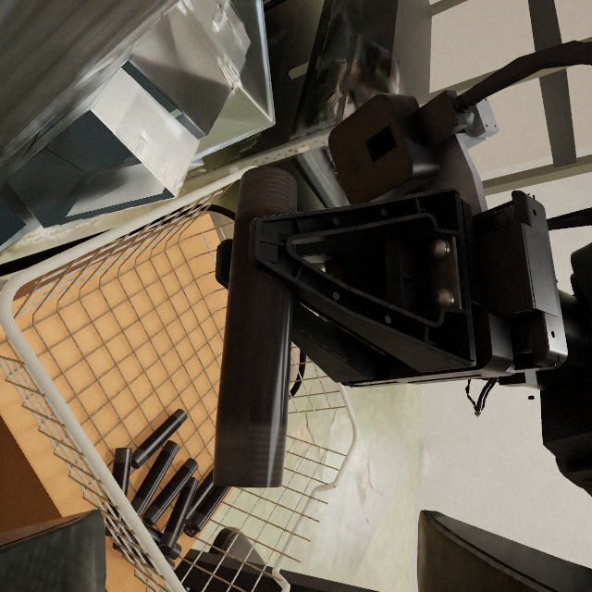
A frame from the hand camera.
Question: How much should the claw move across and up or down to aim at the white wire basket at pixel (156, 559), in cm?
Answer: left: 12.2 / down: 22.6

Question: Should the hand be moved left or right to match up with the spot at (526, 299)?
Answer: right

Question: From the wrist camera view, is the spot at (417, 229) on the gripper's left side?
Answer: no

